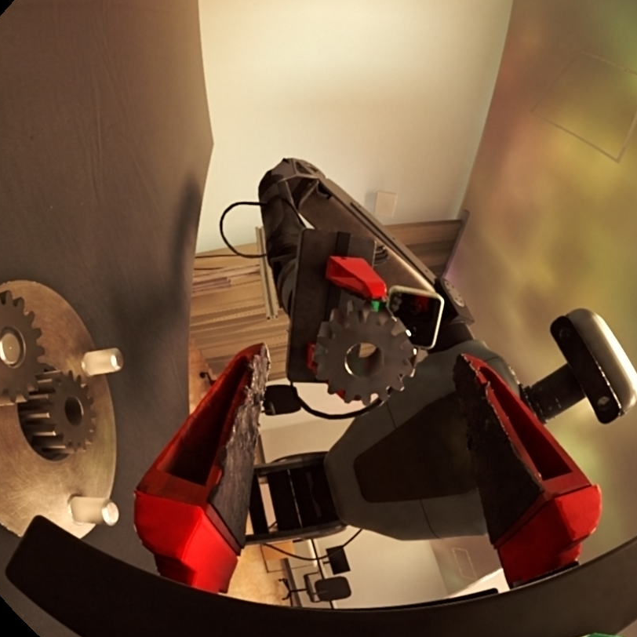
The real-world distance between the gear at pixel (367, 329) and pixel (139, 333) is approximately 0.244 metres.
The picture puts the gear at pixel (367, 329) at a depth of 0.120 metres.
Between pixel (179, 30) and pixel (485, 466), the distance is 0.765 metres.
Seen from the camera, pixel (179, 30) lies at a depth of 0.381 metres.
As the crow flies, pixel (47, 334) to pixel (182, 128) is 0.532 metres.
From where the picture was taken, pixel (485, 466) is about 0.066 metres away.
